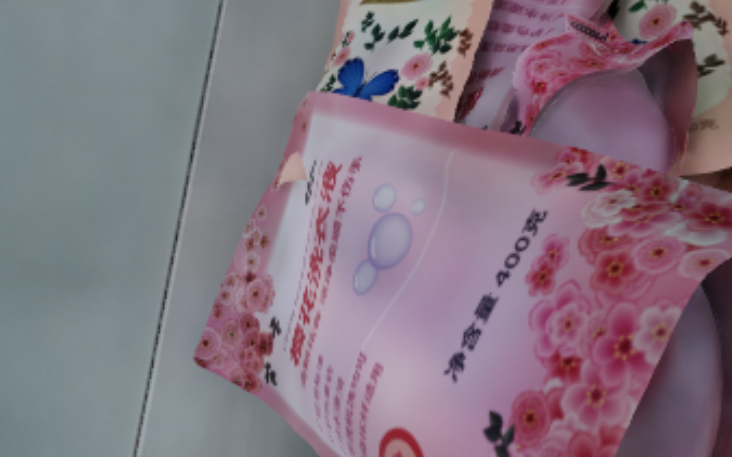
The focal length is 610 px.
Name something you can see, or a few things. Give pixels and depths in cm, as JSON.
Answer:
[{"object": "peach pouch", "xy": [399, 16], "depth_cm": 28.9}, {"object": "pink pouch", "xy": [538, 345], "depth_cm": 12.7}]

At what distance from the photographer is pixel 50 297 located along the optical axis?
0.289 m

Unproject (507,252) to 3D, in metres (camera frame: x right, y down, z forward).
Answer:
(0.036, 0.007, 0.151)

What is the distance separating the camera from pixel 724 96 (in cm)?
21.0

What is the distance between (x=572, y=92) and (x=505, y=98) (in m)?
0.034

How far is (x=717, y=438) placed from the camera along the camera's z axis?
0.445ft

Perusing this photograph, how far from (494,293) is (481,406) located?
0.028m

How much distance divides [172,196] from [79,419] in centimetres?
11.8

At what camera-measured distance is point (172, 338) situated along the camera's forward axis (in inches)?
12.45

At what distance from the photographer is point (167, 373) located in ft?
1.023

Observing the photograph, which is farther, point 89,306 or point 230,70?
point 230,70

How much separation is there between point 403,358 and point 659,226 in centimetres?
7.3

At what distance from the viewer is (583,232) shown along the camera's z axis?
0.132 m

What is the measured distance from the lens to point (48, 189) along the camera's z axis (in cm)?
29.7

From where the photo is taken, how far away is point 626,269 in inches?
4.58

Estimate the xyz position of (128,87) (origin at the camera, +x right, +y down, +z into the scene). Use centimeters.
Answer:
(-11.9, -6.9, 32.7)

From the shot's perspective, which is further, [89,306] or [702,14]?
[89,306]
